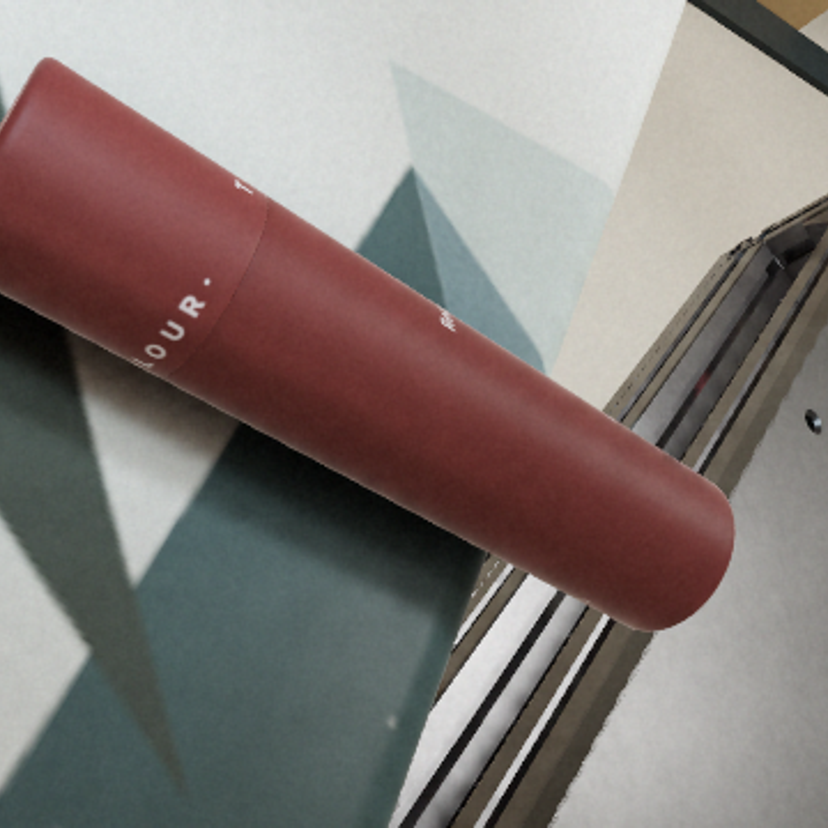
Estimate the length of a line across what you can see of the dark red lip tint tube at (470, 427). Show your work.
Physical size ≈ 2.2 cm
Endpoints: (421, 516), (512, 354)
Apparent size = sqrt((512 - 421)^2 + (516 - 354)^2) = 186 px
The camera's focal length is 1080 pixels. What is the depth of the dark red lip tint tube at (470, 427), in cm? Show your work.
Distance = focal length * physical size / apparent size = 1080 * 2.2 / 186 = 12.8 cm
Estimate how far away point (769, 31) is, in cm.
145.3
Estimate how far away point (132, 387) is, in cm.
12.0
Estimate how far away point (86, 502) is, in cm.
11.2
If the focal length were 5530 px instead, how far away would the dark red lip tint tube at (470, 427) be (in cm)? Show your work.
Distance = focal length * physical size / apparent size = 5530 * 2.2 / 186 = 65.4 cm
